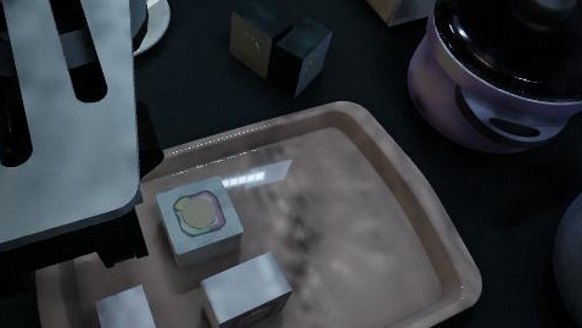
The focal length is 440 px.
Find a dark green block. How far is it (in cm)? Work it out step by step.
Pixel: (245, 42)
Edges: (240, 60), (273, 11)
Size in pixels = sqrt((273 - 240)^2 + (60 - 11)^2) = 59 px
Physical size ≈ 4.2 cm
Distance = focal length * physical size / size in pixels = 440 * 4.2 / 59 = 31.3 cm
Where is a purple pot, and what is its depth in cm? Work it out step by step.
Pixel: (436, 79)
Edges: (411, 58), (560, 130)
Size in pixels = sqrt((560 - 411)^2 + (130 - 58)^2) = 165 px
Physical size ≈ 10.1 cm
Distance = focal length * physical size / size in pixels = 440 * 10.1 / 165 = 26.9 cm
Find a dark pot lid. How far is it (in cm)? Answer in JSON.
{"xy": [569, 64], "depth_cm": 24.2}
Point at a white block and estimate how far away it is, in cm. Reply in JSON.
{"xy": [248, 288], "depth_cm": 19.6}
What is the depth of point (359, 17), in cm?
35.5
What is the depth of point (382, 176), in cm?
27.5
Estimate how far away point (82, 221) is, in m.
0.070
